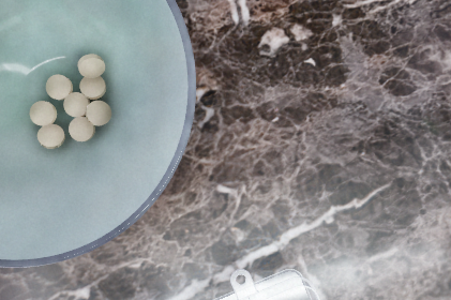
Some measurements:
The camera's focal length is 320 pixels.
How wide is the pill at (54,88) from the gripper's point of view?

1.2 cm.

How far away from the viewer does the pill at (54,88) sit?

15.3 cm.

